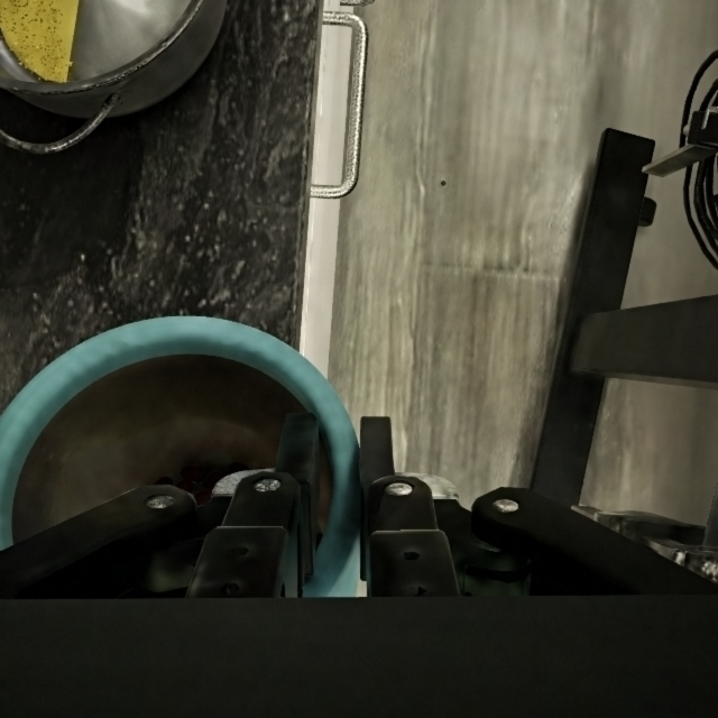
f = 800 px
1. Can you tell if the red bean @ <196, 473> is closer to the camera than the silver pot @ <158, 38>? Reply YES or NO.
YES
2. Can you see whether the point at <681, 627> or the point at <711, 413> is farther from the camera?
the point at <711, 413>
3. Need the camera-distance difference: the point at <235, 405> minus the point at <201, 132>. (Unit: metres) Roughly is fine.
approx. -0.12 m
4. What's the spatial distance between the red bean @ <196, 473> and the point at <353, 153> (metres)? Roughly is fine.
approx. 0.27 m
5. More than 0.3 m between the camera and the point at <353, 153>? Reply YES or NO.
YES
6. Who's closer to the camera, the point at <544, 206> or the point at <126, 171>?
the point at <126, 171>
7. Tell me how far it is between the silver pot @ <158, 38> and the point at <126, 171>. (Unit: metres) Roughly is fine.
approx. 0.06 m
